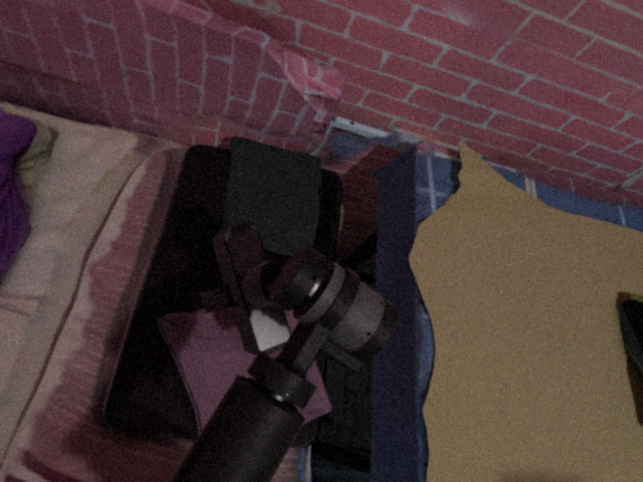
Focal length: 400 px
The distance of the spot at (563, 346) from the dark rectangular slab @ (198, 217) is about 64 centimetres.
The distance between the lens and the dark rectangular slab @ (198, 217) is 69 centimetres.
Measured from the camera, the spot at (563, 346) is 64 centimetres away.
